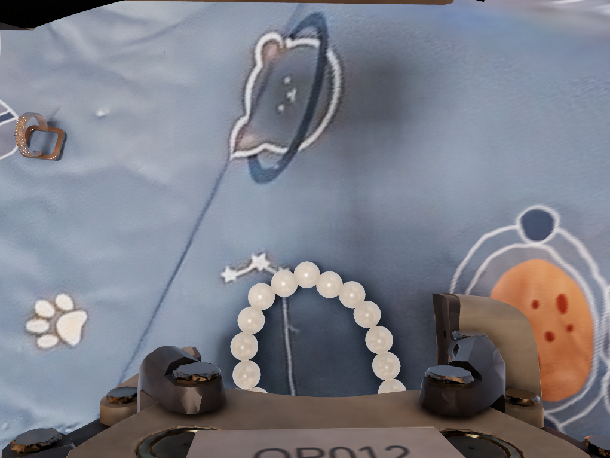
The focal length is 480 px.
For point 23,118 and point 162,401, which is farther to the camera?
point 23,118

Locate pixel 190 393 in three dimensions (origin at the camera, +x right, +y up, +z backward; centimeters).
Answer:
(-1.8, -2.6, -7.5)

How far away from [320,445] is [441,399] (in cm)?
2.2

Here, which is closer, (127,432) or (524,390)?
(127,432)

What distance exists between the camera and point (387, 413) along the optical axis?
7.8cm

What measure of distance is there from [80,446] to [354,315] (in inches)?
4.72

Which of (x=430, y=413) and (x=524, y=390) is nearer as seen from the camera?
(x=430, y=413)

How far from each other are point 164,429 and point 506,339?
0.082 m

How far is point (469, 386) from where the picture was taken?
78mm

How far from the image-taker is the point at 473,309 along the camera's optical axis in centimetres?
12.0

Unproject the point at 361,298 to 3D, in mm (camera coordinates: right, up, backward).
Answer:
(21, -25, -173)

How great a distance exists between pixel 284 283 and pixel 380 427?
10.4 centimetres

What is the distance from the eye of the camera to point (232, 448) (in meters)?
0.064

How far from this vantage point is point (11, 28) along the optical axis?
15mm

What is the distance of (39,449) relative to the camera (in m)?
0.080

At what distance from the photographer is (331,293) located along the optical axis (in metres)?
0.174

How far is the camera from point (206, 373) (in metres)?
0.077

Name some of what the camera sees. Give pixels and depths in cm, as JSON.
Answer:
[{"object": "brown accessory", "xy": [24, 150], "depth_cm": 18.5}, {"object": "white pearl bracelet", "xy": [286, 286], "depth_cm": 17.3}]
